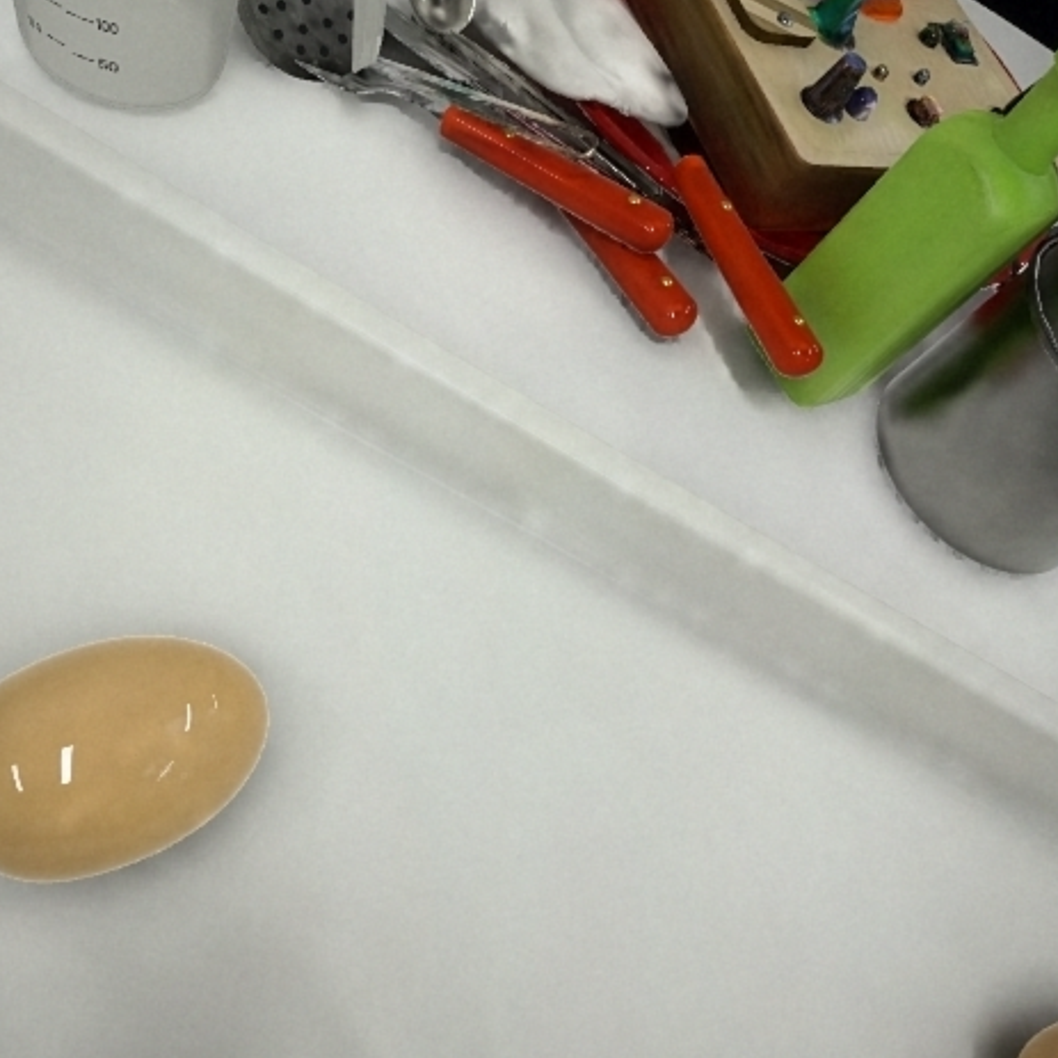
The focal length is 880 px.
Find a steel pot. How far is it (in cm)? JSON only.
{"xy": [965, 421], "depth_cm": 28.3}
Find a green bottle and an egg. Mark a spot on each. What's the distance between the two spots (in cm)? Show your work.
Green bottle: pixel (935, 266), depth ~ 25.9 cm
Egg: pixel (81, 798), depth ~ 15.6 cm
Difference across the image ~ 25.1 cm
Depth difference = 25.9 - 15.6 = 10.3 cm
Straight-line distance = sqrt(difference across the image**2 + depth difference**2) = sqrt(25.1**2 + 10.3**2) = 27.1 cm
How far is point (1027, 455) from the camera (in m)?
0.270
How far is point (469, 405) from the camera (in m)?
0.239
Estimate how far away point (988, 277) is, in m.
0.273
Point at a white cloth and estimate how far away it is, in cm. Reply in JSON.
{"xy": [583, 23], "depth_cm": 32.9}
